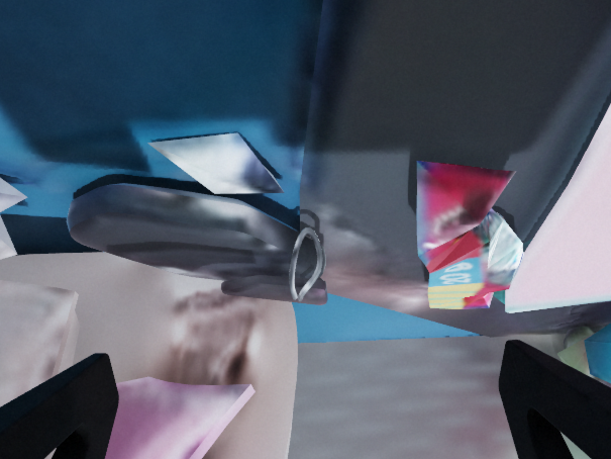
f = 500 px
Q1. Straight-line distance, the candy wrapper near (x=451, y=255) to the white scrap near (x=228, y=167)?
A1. 3.3 inches.

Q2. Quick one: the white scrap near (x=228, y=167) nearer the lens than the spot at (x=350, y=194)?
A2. Yes.

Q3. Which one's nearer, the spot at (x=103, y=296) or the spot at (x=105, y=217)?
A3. The spot at (x=105, y=217).

